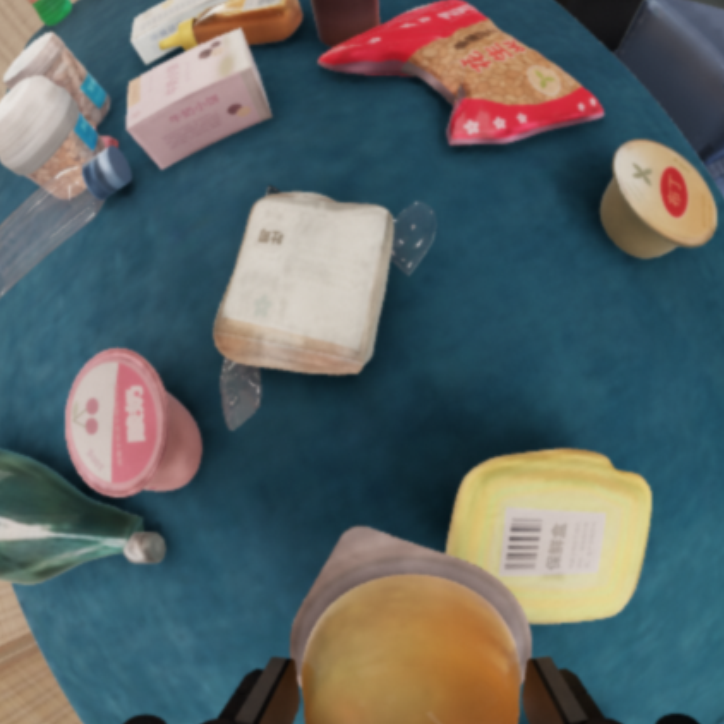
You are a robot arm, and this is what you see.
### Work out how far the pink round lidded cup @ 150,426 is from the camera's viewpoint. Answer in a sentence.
Relative to the camera, the pink round lidded cup @ 150,426 sits at a depth of 17.5 cm.

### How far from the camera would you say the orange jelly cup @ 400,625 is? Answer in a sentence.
The z-distance from the camera to the orange jelly cup @ 400,625 is 9.1 cm.

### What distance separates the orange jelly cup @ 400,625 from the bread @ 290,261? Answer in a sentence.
The orange jelly cup @ 400,625 and the bread @ 290,261 sit about 16.6 cm from each other.

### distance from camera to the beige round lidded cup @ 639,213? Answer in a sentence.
Relative to the camera, the beige round lidded cup @ 639,213 sits at a depth of 17.4 cm.

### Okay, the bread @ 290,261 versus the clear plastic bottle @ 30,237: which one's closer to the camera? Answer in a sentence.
Weighing the bread @ 290,261 against the clear plastic bottle @ 30,237 for camera distance, the nearer is the bread.

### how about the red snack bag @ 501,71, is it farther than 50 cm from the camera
no

